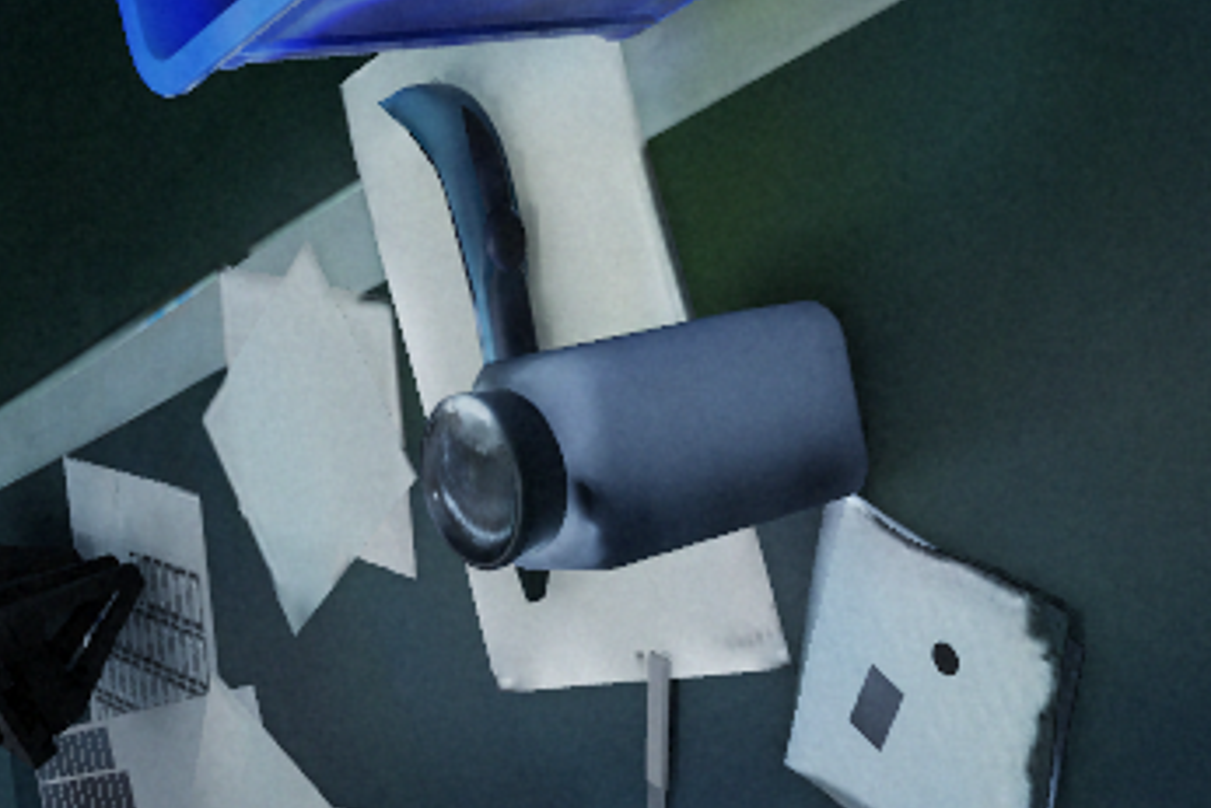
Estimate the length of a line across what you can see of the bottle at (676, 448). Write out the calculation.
Actual size ≈ 6.0 cm
Opposite edges: (652, 329), (696, 541)
Size in pixels = √((696 - 652)² + (541 - 329)²) = 217 px
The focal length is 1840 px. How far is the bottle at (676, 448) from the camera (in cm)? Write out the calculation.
Depth = focal length × actual size / size in pixels = 1840 × 6.0 / 217 = 50.9 cm
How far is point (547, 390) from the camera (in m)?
0.51
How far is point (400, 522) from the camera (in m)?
0.77
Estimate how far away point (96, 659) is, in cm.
93.6
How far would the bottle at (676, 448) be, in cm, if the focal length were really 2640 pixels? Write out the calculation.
Depth = focal length × actual size / size in pixels = 2640 × 6.0 / 217 = 73.0 cm
